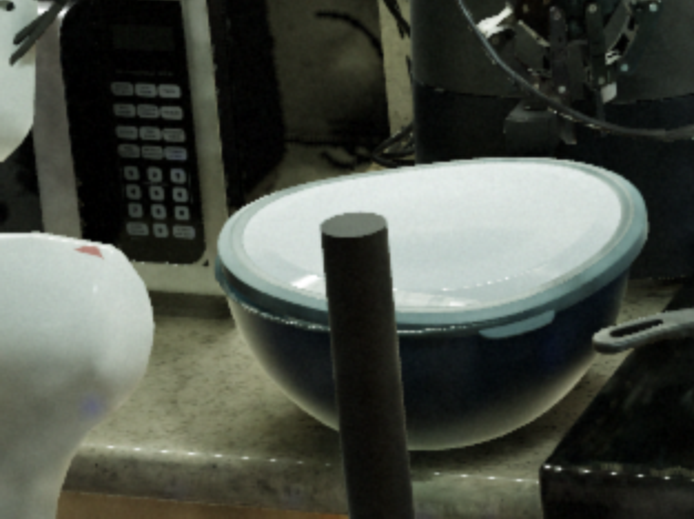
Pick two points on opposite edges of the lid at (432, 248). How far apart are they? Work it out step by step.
Physical size ≈ 29.4 cm
Edge pixels: (217, 248), (640, 248)
Size in the image = 640 − 217 = 423 px
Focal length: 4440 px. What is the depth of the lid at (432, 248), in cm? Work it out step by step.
Depth = focal length × physical size / size in the image = 4440 × 29.4 / 423 = 308.6 cm
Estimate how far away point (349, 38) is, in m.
3.500
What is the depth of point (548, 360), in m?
3.016
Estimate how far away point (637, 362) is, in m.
3.053
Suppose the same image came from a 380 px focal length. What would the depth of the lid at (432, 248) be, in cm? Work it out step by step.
Depth = focal length × physical size / size in the image = 380 × 29.4 / 423 = 26.4 cm
